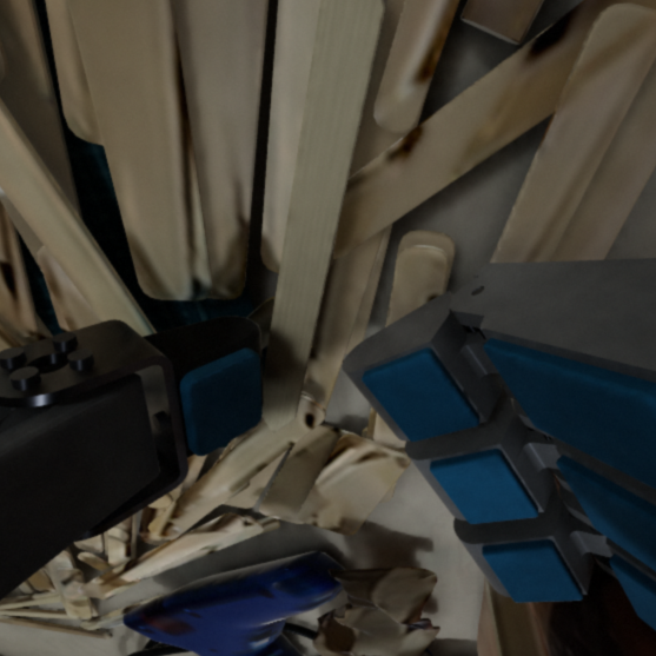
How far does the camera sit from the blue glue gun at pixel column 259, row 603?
180 mm.
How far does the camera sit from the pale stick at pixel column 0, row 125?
81 mm.
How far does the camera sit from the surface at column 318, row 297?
101 mm.
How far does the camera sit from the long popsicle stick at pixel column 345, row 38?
73 mm.
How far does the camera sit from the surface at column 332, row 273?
106 mm.
